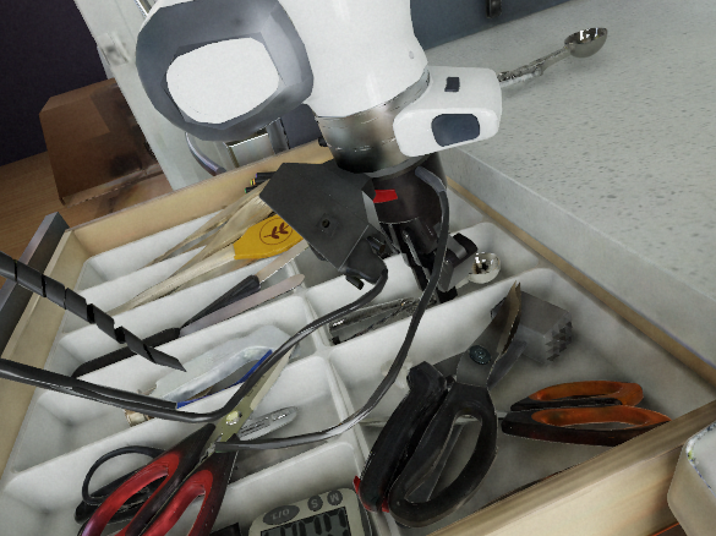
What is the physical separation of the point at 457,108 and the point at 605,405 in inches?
8.73

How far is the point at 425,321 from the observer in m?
0.41

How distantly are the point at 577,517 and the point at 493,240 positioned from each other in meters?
0.32

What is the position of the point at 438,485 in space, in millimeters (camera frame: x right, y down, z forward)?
(59, 158, 326)

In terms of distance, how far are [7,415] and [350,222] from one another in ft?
1.21

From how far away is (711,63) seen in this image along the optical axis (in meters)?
0.42

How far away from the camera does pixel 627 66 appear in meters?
0.47

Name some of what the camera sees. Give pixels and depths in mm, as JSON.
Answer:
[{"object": "yellow spatula", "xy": [269, 235], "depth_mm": 561}, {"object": "black handled shears", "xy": [421, 438], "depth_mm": 297}, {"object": "orange handled kitchen scissors", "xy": [550, 420], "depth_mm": 308}, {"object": "red handled scissors", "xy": [178, 488], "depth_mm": 305}]

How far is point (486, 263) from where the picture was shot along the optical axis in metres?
0.50

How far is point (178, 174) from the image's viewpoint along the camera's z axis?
2.06 m

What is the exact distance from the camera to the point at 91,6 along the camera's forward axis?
1680 millimetres

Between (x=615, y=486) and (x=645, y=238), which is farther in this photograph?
(x=645, y=238)

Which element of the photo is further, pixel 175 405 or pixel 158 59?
pixel 158 59

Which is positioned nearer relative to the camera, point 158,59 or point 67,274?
point 158,59

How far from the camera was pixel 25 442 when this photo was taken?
400 mm

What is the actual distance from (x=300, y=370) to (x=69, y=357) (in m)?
0.30

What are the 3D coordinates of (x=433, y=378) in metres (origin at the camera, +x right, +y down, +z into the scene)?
(0.055, 0.081, 0.329)

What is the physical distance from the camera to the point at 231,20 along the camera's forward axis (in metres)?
0.25
